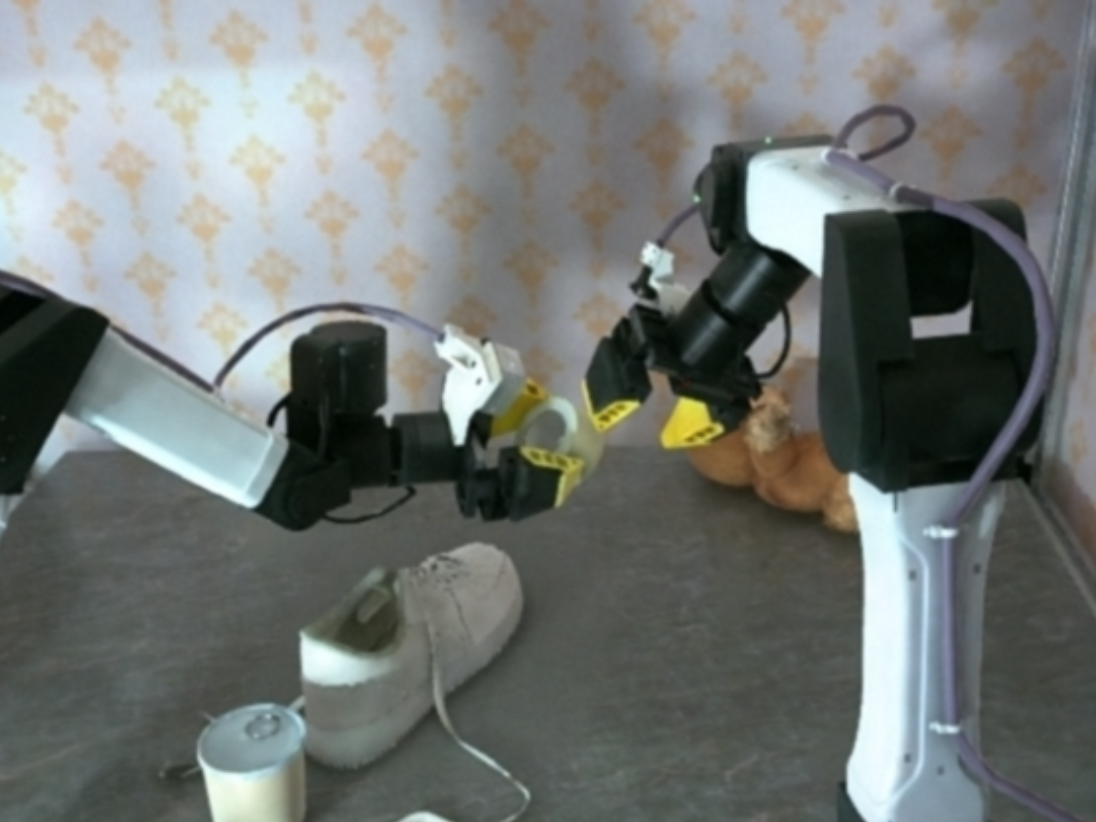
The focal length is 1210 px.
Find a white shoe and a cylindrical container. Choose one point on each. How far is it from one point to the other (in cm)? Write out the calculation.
White shoe: pixel (352, 653), depth ≈ 90.8 cm
Cylindrical container: pixel (239, 763), depth ≈ 83.8 cm
Gap across the image ≈ 9.5 cm
Depth gap = 90.8 − 83.8 = 7.0 cm
Distance = √(gap across the image² + depth gap²) = √(9.5² + 7.0²) = 11.8 cm
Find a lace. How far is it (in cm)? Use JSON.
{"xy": [415, 819], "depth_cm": 88.7}
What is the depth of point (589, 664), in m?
1.046
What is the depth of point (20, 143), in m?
1.323
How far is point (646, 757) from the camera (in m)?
0.937
